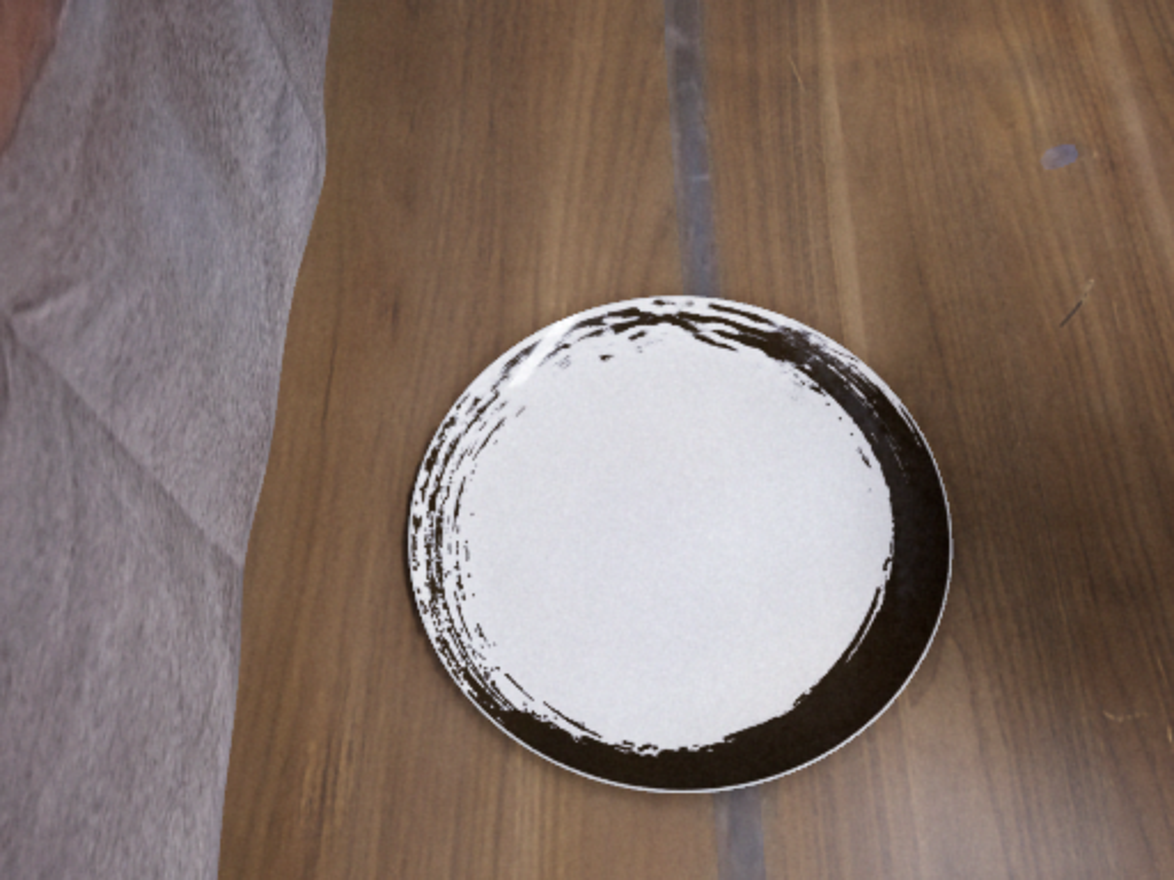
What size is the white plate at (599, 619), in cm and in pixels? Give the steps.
Real size ≈ 26.1 cm
Edges: (408, 544), (951, 544)
Size in the image = 951 − 408 = 543 px
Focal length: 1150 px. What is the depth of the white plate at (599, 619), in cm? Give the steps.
Depth = focal length × real size ÷ size in the image = 1150 × 26.1 ÷ 543 = 55.3 cm
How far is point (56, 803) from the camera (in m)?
0.338
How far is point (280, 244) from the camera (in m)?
0.557
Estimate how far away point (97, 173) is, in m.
0.371
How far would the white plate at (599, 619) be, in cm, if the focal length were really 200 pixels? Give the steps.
Depth = focal length × real size ÷ size in the image = 200 × 26.1 ÷ 543 = 9.6 cm
